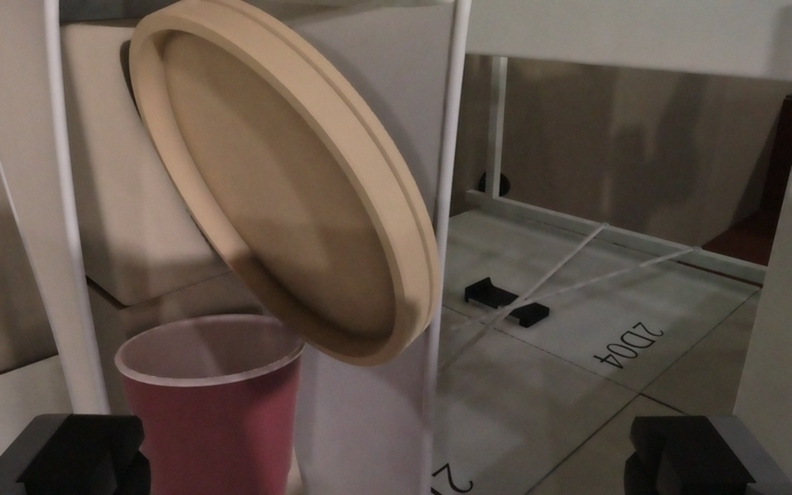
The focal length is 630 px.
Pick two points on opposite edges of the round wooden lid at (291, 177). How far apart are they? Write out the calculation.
Physical size ≈ 13.8 cm
Edge pixels: (164, 7), (413, 340)
Size in the image = sqrt((413 - 164)^2 + (340 - 7)^2) = 416 px
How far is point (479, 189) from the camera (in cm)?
127.7
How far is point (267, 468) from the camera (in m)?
0.281
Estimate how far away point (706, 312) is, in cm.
85.4
